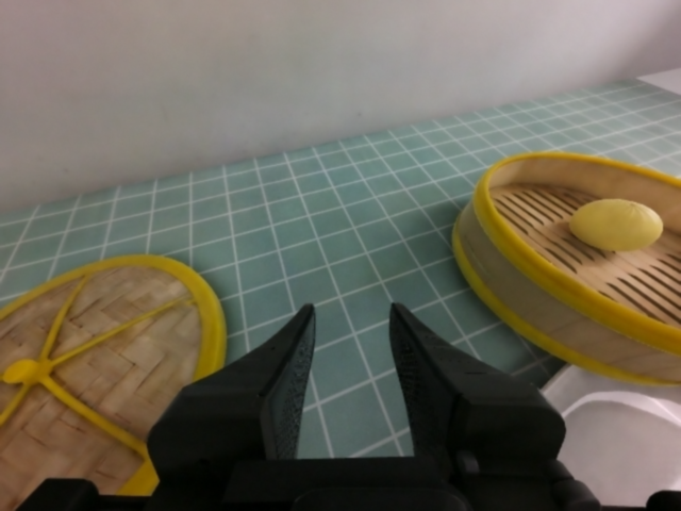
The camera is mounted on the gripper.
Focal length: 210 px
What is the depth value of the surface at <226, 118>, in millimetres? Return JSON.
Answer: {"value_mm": 289}
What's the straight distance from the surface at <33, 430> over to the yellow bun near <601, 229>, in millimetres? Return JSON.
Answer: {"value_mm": 445}
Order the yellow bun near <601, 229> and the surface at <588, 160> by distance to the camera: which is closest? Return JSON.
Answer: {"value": "yellow bun near <601, 229>"}
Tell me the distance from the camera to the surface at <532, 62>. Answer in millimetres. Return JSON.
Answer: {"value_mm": 386}
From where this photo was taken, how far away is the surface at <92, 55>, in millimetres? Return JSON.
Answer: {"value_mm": 209}
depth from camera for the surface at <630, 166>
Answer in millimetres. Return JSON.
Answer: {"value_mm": 222}
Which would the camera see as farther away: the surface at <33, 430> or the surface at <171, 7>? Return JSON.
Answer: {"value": "surface at <171, 7>"}
